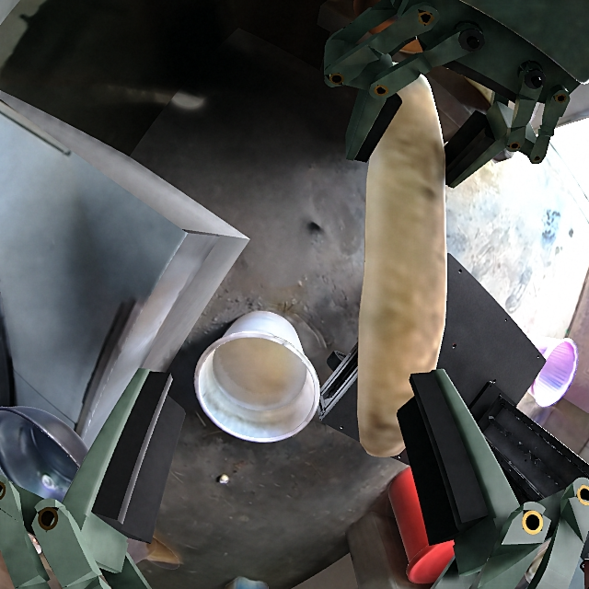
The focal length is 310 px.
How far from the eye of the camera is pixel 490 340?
722mm

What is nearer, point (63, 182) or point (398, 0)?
point (398, 0)

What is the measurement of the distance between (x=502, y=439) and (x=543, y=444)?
138 millimetres

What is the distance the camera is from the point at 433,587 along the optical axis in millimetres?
48

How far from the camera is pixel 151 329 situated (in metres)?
0.39

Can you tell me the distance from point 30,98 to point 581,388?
86.73 inches

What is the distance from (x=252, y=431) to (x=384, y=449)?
72.7cm

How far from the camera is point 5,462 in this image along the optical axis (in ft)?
0.86

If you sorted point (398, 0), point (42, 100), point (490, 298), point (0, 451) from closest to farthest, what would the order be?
point (398, 0)
point (0, 451)
point (42, 100)
point (490, 298)

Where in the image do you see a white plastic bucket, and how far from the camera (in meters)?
(258,398), 0.887 meters

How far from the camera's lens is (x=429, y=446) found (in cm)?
7.7

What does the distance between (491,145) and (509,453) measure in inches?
32.47

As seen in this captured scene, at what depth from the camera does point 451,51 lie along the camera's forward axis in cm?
7.8

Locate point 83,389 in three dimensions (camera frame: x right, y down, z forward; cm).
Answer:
(-26.0, 11.7, 30.1)

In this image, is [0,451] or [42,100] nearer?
[0,451]

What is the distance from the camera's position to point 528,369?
0.75 m

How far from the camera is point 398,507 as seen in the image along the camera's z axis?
1064mm

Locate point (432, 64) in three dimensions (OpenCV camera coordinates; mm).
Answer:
(54, -90, 88)
